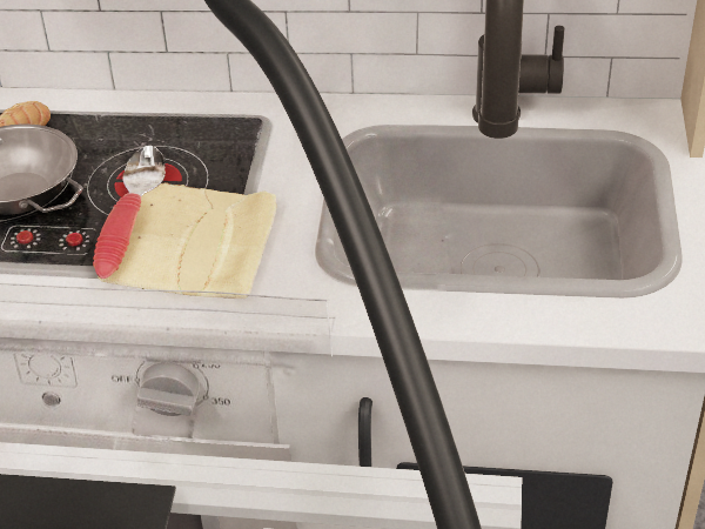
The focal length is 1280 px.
Query: Give me the depth of the oven knob at (175, 381).
1) 0.86 m 2) 0.49 m
Result: 1
Query: camera-to-surface at (608, 206) minus camera-to-red handled utensil at (113, 238)?
1) 0.02 m 2) 0.13 m 3) 0.04 m 4) 0.07 m
Result: 2
Query: Which one's further back, the surface at (356, 392) or the surface at (180, 92)?
1) the surface at (356, 392) 2) the surface at (180, 92)
Result: 2
